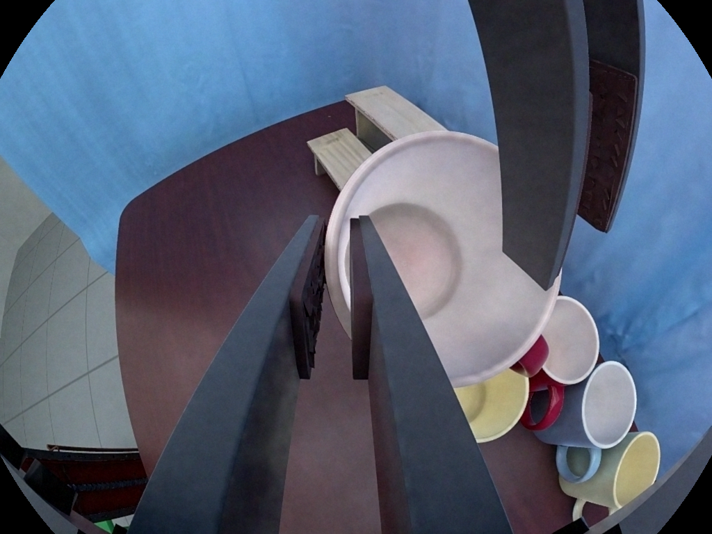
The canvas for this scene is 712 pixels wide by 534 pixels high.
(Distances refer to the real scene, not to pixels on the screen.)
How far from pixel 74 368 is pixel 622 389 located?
2.16 metres

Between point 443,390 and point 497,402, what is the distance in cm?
24.7

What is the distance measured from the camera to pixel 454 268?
0.16 meters

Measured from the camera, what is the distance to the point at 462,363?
0.09m

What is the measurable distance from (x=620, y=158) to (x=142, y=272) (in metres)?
0.52

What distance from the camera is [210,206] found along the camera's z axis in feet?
1.34

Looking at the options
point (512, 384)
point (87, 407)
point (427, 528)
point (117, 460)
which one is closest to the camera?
point (427, 528)

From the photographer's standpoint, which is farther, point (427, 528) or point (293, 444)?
point (293, 444)

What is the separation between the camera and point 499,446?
225mm

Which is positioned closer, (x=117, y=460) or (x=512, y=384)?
(x=512, y=384)

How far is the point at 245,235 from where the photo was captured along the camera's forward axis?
37.2 cm

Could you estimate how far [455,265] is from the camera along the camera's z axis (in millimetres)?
163

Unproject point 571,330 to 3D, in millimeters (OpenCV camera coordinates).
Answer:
(218, 65, 217)

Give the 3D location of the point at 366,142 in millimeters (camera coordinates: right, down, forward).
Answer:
(17, -194, 405)

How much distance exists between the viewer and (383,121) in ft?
1.00

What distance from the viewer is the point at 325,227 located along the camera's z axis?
90 mm

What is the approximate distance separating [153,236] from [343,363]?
1.267ft

